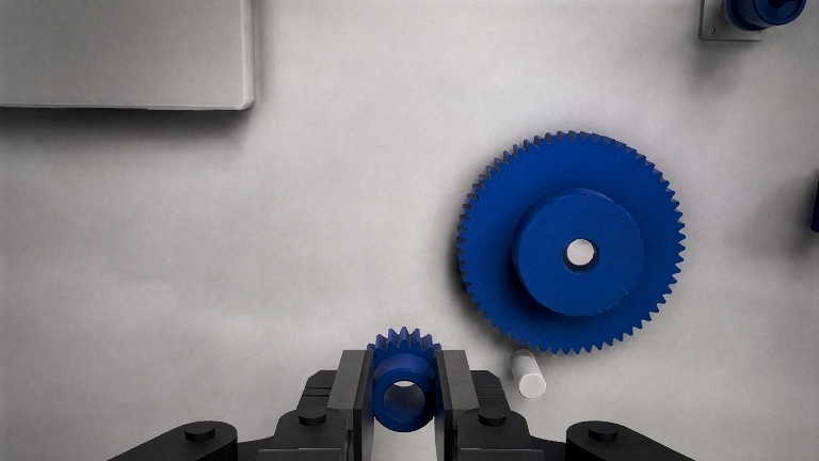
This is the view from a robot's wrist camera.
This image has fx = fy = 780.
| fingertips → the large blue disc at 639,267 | 7.4 centimeters. |
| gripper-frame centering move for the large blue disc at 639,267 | Right by 6.2 centimeters, then up by 2.3 centimeters. |
